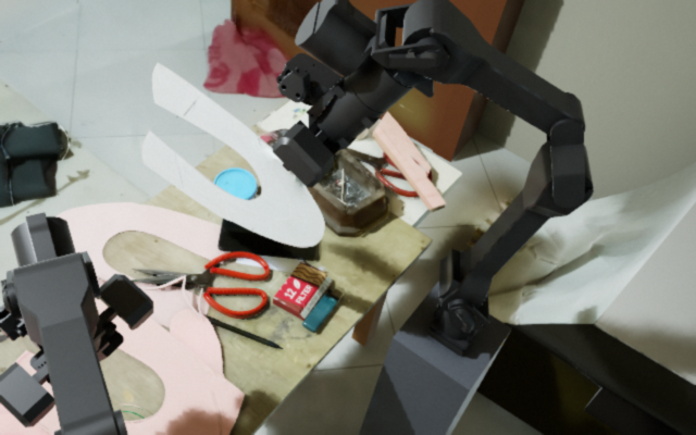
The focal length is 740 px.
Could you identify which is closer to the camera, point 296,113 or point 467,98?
point 296,113

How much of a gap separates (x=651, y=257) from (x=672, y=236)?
77 mm

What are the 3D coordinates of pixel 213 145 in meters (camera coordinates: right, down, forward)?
(-0.396, -0.213, 2.195)

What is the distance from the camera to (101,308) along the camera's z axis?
1.105 metres

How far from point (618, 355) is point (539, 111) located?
2.239ft

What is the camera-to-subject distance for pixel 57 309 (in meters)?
0.641

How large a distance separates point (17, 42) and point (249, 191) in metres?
1.517

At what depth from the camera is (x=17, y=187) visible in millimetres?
1974

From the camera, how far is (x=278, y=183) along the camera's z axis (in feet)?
3.105

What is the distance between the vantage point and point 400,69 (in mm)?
743

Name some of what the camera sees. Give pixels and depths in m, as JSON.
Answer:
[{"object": "pink foam strip", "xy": [406, 163], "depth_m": 1.363}, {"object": "red-handled scissors", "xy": [372, 162], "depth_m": 1.373}, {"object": "red cigarette pack", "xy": [310, 284], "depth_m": 1.169}, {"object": "pink foam cutout", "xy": [198, 331], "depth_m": 1.101}]

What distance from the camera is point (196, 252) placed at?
3.928 ft

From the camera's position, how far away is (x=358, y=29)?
74.6cm

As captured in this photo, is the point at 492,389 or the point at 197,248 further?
the point at 492,389

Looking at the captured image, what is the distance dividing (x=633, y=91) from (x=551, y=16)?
29.5cm

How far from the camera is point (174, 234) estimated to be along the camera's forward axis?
1215mm

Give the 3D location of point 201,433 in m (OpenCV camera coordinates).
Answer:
(-0.197, 0.291, 1.005)
